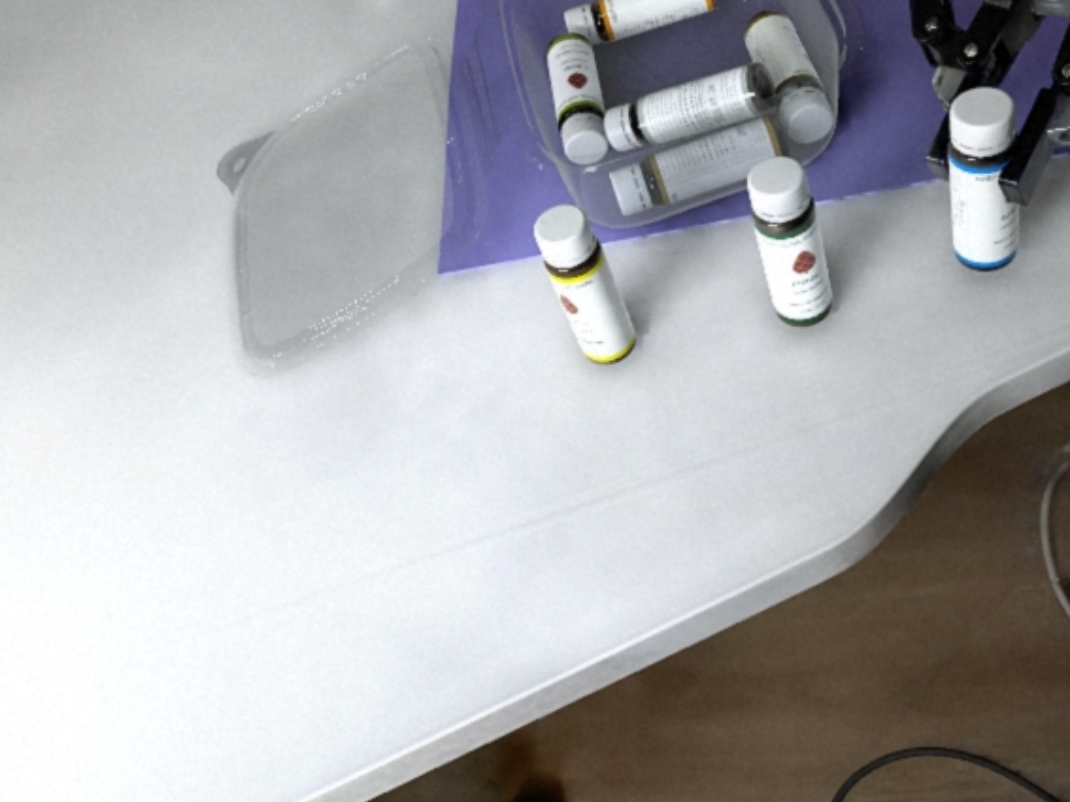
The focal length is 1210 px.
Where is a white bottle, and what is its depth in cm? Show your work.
Pixel: (987, 223)
Edges: (951, 203), (1007, 201)
Size in the image = √((1007 − 951)² + (203 − 201)²) = 56 px
Real size ≈ 2.0 cm
Distance from the camera = focal length × real size ÷ size in the image = 1210 × 2.0 ÷ 56 = 43.2 cm
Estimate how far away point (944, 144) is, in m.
0.442
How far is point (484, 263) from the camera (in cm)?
56.9
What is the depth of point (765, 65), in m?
0.560
